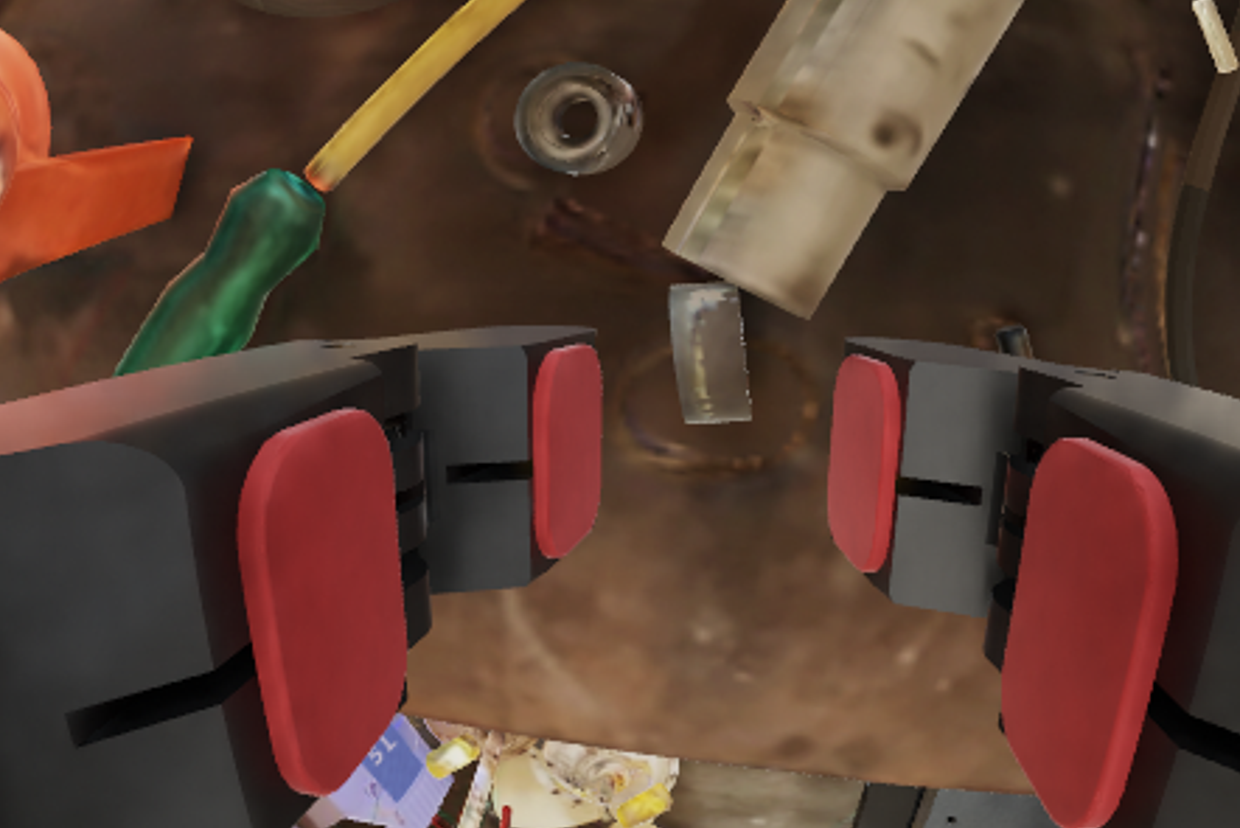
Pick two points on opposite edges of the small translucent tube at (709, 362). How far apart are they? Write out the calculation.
Actual span ≈ 2.7 cm
Edge pixels: (702, 283), (715, 420)
Apparent span = √((715 - 702)² + (420 - 283)²) = 138 px
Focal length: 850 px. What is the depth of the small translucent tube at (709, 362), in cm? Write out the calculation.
Depth = focal length × actual span / apparent span = 850 × 2.7 / 138 = 16.6 cm
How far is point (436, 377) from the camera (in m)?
0.118
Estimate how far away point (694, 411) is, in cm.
16.6
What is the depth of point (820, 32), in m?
0.131
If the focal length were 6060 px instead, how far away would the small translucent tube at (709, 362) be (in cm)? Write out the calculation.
Depth = focal length × actual span / apparent span = 6060 × 2.7 / 138 = 118.6 cm
